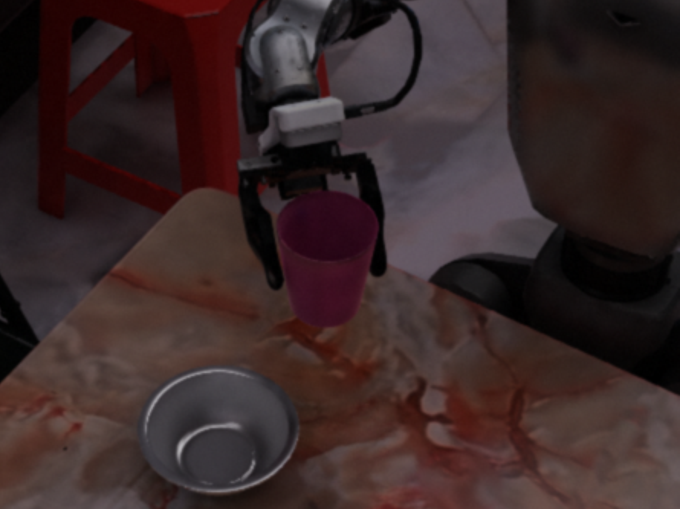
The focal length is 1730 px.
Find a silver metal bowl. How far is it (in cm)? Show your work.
Location: (223, 416)
Endpoints: (137, 430), (299, 430)
Size in the image = 299 - 137 = 162 px
True size ≈ 12.6 cm
Depth = focal length · true size / size in the image = 1730 · 12.6 / 162 = 134.6 cm
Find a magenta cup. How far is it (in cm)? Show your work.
Location: (327, 275)
Endpoints: (327, 189), (327, 327)
Size in the image = 327 - 189 = 138 px
True size ≈ 10.3 cm
Depth = focal length · true size / size in the image = 1730 · 10.3 / 138 = 129.1 cm
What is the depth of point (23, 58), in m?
2.668
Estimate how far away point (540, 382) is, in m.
1.445
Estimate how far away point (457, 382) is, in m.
1.444
